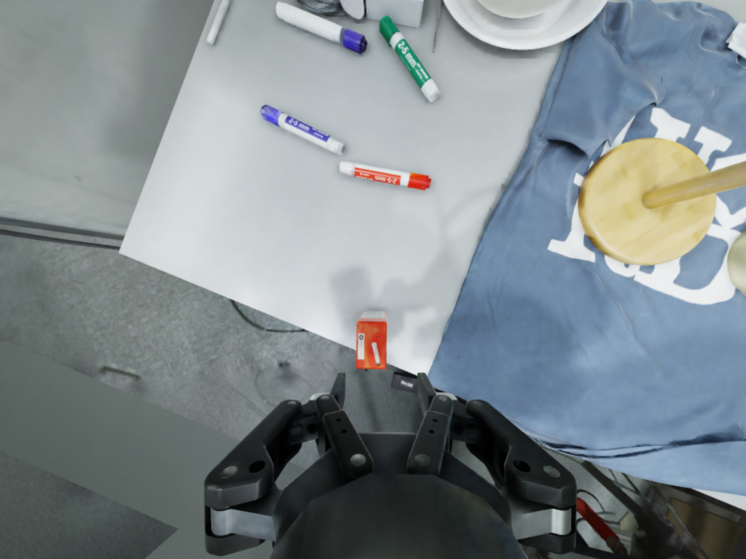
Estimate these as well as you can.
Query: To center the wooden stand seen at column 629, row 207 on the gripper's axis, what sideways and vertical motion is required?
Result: 32.2 centimeters to the right and 17.4 centimeters up
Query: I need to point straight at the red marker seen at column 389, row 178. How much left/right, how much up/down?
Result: 1.5 centimeters to the right and 21.4 centimeters up
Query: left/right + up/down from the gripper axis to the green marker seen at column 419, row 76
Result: 5.5 centimeters to the right and 34.7 centimeters up
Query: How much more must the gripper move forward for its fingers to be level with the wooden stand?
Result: 11.5 centimeters
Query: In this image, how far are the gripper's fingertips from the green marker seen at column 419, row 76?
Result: 37.4 centimeters
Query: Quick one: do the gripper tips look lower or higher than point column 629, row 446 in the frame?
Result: higher
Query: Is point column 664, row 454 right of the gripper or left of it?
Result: right
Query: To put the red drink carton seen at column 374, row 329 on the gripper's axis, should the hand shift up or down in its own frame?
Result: up
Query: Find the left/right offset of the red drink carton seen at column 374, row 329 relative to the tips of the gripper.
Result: 0.5 centimeters to the left
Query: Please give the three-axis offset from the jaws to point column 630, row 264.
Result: 33.5 centimeters to the right, 10.0 centimeters up and 12.4 centimeters forward
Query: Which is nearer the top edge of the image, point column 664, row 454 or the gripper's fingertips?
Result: the gripper's fingertips
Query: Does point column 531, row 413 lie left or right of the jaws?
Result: right
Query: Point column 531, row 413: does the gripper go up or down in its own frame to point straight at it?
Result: down
